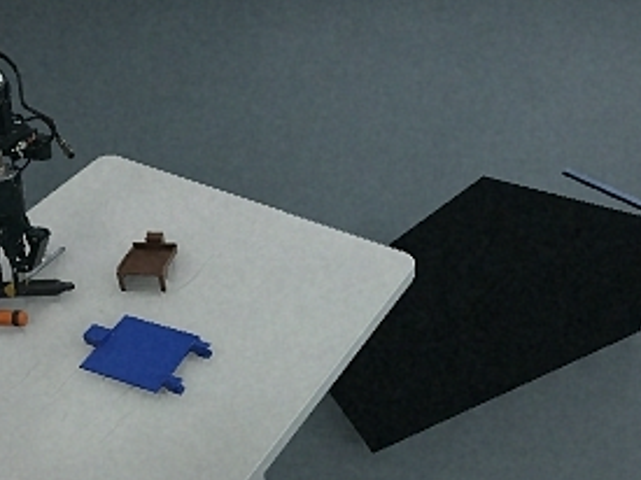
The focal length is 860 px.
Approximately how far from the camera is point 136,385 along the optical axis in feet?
3.409

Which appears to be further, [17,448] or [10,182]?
[10,182]

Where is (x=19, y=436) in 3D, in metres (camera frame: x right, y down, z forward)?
(-0.360, 0.237, 0.988)

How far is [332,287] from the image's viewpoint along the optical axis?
1188 mm

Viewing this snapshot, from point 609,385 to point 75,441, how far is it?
1420 millimetres

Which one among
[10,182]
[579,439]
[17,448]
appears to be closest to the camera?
[17,448]

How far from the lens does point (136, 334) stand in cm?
111.3

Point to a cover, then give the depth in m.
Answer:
[124,360], 1.075 m

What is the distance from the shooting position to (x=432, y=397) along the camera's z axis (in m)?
1.872

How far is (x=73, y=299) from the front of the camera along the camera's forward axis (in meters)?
1.182

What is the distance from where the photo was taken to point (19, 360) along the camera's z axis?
109.0 centimetres

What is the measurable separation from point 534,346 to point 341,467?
512 mm

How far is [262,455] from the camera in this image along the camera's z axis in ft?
3.157

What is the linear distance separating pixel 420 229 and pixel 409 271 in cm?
77.2

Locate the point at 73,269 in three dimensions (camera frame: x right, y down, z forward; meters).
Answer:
(-0.363, 0.044, 1.235)

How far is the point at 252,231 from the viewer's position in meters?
1.293

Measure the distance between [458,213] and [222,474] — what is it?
1199 mm

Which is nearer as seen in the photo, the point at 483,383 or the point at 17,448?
the point at 17,448
